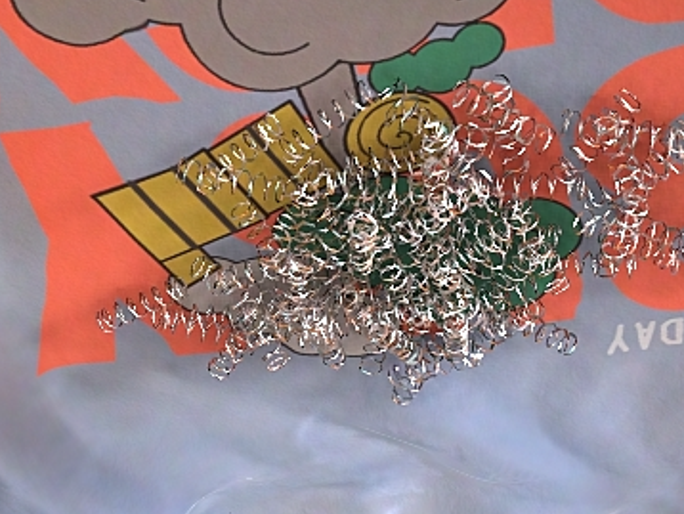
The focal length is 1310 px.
the spot at 356,400 z distance from camera: 27 cm.
spatial distance the spot at 537,180 to the spot at 325,230: 4 cm.
the spot at 549,94 camera distance: 22 cm.
the spot at 537,180 camera range: 23 cm.
